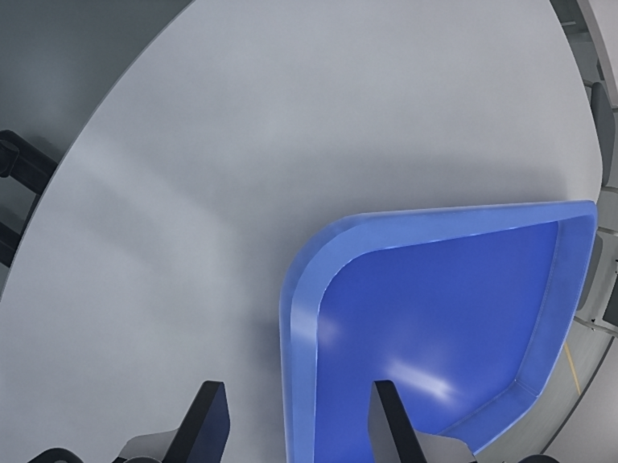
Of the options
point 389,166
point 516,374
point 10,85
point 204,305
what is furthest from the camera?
point 10,85

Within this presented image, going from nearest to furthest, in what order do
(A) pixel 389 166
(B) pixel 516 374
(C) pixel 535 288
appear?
1. (A) pixel 389 166
2. (C) pixel 535 288
3. (B) pixel 516 374

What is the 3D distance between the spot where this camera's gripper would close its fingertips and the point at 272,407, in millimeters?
109

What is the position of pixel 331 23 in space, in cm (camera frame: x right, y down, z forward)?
(1.2, -10.8, 13.8)

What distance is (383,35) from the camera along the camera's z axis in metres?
0.150

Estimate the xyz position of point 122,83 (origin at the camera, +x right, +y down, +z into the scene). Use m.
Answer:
(-0.081, -0.064, 0.109)

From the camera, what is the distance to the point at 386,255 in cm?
18.1

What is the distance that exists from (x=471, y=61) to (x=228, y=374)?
0.260 m

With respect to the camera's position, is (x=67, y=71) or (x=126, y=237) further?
(x=67, y=71)

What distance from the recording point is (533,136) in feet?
0.747

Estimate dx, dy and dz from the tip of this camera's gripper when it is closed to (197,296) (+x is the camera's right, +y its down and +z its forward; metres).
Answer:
(-0.051, -0.024, 0.054)

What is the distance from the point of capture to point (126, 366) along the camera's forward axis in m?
0.138

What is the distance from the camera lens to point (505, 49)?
0.192 metres

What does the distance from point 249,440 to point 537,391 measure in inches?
14.94

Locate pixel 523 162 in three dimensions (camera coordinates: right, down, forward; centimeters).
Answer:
(18.9, -6.1, 22.7)

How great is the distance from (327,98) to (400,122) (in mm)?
47

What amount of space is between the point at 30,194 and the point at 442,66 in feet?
3.276

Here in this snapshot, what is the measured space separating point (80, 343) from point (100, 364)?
16 millimetres

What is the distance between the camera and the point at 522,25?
0.196m

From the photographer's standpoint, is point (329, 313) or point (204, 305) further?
point (329, 313)

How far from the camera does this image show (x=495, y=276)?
9.37 inches

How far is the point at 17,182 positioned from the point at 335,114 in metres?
0.971

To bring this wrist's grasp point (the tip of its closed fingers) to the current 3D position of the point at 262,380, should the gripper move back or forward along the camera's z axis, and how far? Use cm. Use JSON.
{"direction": "forward", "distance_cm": 8.2}

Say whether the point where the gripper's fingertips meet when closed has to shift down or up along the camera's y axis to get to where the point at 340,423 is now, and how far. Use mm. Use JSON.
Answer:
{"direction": "down", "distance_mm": 90}

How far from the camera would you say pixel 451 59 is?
0.172m

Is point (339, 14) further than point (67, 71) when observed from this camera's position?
No

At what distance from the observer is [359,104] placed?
15.5cm
